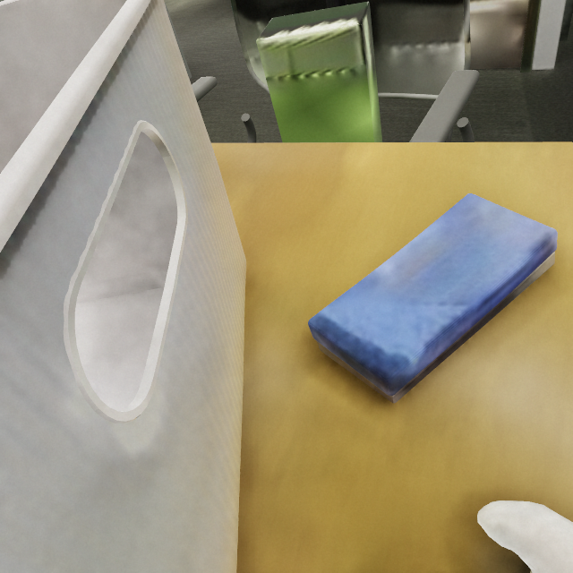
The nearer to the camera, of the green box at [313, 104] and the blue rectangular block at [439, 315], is the blue rectangular block.
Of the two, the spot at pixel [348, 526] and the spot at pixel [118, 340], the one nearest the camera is the spot at pixel [348, 526].
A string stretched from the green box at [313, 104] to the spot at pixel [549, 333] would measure 66cm.
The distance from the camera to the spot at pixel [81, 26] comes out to 20cm.
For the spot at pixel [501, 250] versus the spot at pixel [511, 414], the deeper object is the spot at pixel [501, 250].
